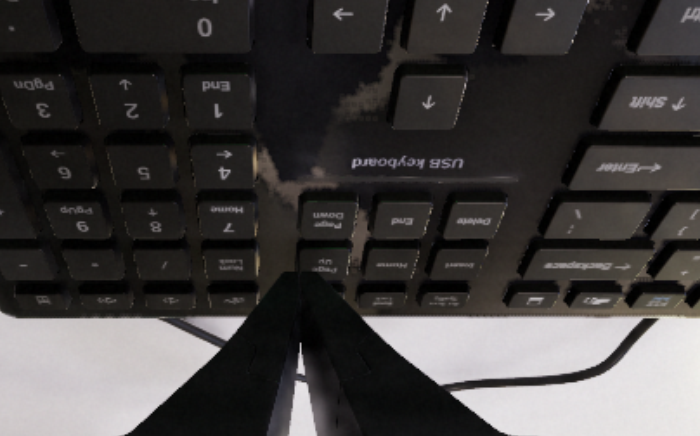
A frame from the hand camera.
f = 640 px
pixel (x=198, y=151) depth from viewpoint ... 14 centimetres
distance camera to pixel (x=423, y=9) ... 12 centimetres
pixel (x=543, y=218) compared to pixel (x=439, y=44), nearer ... Pixel (x=439, y=44)
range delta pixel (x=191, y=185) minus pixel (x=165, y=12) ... 4 centimetres
